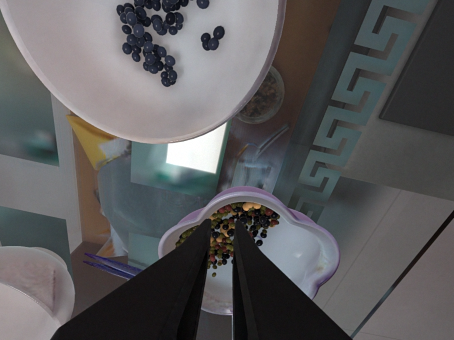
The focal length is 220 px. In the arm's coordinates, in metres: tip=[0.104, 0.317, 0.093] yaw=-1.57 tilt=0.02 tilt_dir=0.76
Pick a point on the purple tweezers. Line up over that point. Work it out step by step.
Purple tweezers: pixel (119, 270)
Spot straight below the gripper: (229, 168)
Error right in the picture: about -0.113 m
Error up in the picture: about -0.130 m
Picture right, in the arm's axes = (cos(yaw), sin(yaw)) = (cos(-1.57), sin(-1.57)) = (0.001, -1.000)
Picture up, in the arm's axes = (-sin(yaw), cos(yaw)) = (1.000, 0.001)
Move = error right * picture right + error up * picture up = -0.113 * (0.001, -1.000) + (-0.130) * (1.000, 0.001) = (-0.130, 0.113) m
New position = tip + move = (0.104, 0.317) + (-0.130, 0.113) = (-0.026, 0.430) m
Distance to move = sqrt((-0.130)^2 + 0.113^2) = 0.172 m
Lined up before the move (within 0.02 m)? 0.172 >= 0.02, so no
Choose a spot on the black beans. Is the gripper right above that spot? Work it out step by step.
Black beans: pixel (156, 20)
Spot straight below the gripper: (229, 168)
Error right in the picture: about -0.047 m
Error up in the picture: about 0.100 m
Picture right, in the arm's axes = (cos(yaw), sin(yaw)) = (cos(-1.57), sin(-1.57)) = (0.001, -1.000)
Picture up, in the arm's axes = (-sin(yaw), cos(yaw)) = (1.000, 0.001)
Move = error right * picture right + error up * picture up = -0.047 * (0.001, -1.000) + 0.100 * (1.000, 0.001) = (0.100, 0.047) m
New position = tip + move = (0.104, 0.317) + (0.100, 0.047) = (0.204, 0.364) m
Distance to move = sqrt(0.100^2 + 0.047^2) = 0.110 m
Lined up (within 0.02 m)? 0.110 >= 0.02, so no
